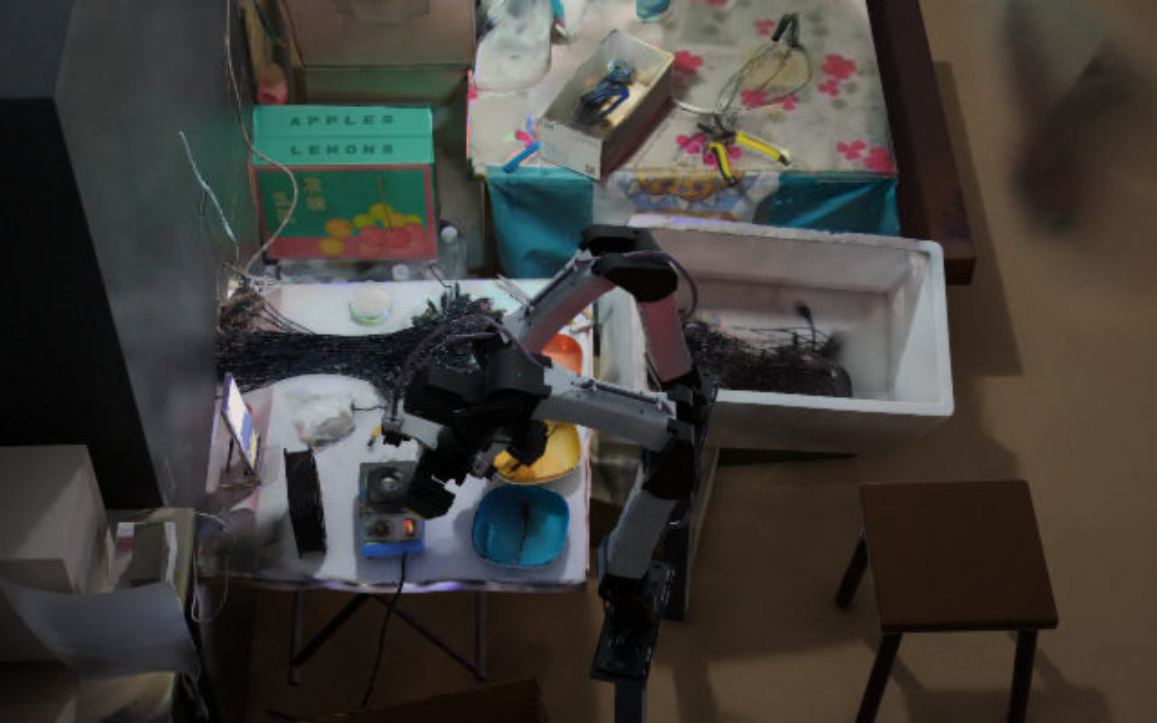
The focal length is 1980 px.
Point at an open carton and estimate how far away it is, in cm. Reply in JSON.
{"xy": [577, 132], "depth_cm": 337.4}
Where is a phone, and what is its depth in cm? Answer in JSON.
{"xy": [232, 398], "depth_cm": 292.1}
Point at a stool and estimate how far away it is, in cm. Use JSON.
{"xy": [989, 572], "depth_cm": 313.8}
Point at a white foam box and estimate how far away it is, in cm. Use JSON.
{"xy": [893, 338], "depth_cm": 361.4}
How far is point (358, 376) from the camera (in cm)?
315.7
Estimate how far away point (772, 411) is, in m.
3.307
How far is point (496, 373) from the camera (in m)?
2.444
